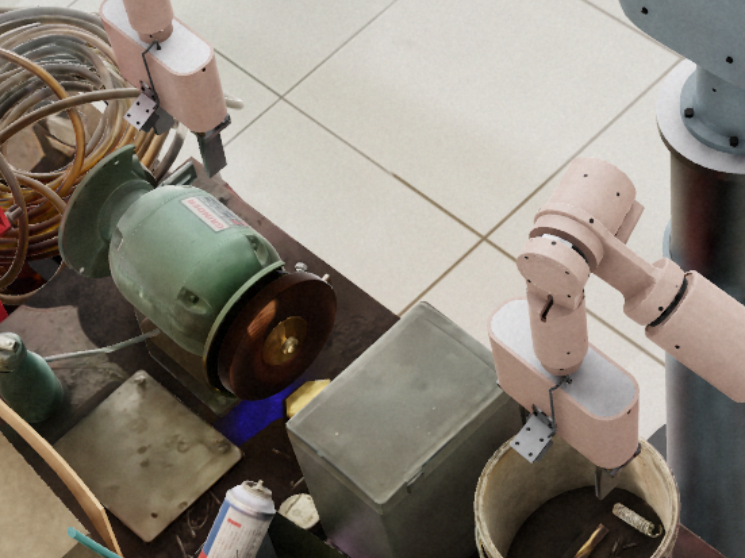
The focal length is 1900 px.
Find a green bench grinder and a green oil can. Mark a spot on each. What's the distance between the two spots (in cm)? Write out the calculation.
Green bench grinder: at (256, 314), depth ~ 200.1 cm
Green oil can: at (38, 397), depth ~ 218.5 cm
Gap in the image plane ~ 27.3 cm
Depth gap = 218.5 - 200.1 = 18.4 cm
Straight-line distance = sqrt(gap in the image plane**2 + depth gap**2) = sqrt(27.3**2 + 18.4**2) = 32.9 cm
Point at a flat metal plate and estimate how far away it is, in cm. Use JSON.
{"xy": [164, 442], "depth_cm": 216.1}
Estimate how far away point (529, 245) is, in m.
1.491
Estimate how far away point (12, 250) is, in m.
2.819
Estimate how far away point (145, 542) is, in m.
2.089
